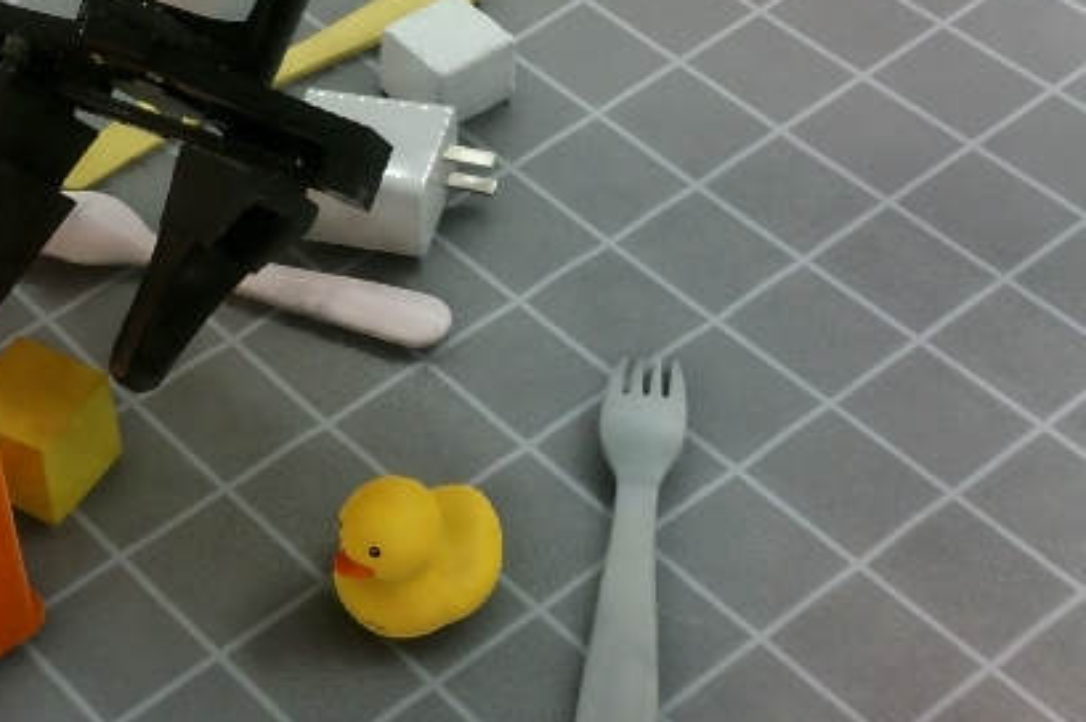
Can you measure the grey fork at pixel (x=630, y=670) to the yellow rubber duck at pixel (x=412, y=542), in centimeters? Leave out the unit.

7

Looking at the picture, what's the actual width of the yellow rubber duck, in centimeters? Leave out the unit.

5

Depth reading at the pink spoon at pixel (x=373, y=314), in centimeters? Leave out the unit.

76

